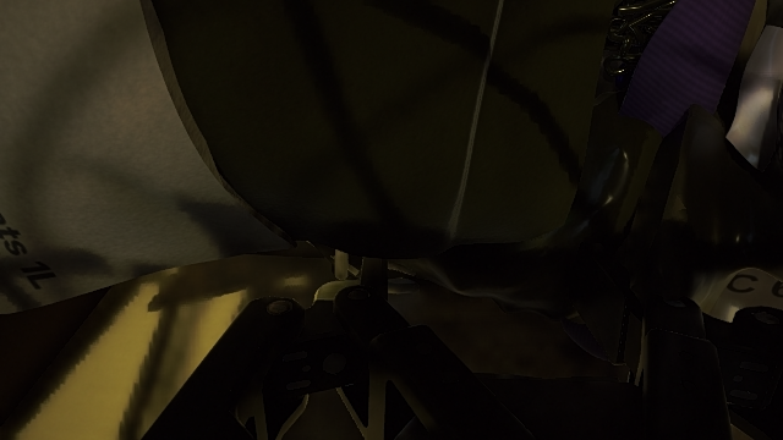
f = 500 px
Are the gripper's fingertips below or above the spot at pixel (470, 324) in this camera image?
Above
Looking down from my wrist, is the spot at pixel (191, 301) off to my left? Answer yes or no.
Yes
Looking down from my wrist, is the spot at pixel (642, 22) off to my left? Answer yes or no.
No
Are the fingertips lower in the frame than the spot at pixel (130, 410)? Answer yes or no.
No
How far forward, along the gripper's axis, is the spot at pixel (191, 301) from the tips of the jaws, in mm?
10 mm
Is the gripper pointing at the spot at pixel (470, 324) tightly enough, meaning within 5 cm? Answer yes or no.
Yes
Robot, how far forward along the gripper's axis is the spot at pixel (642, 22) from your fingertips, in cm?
0.8 cm
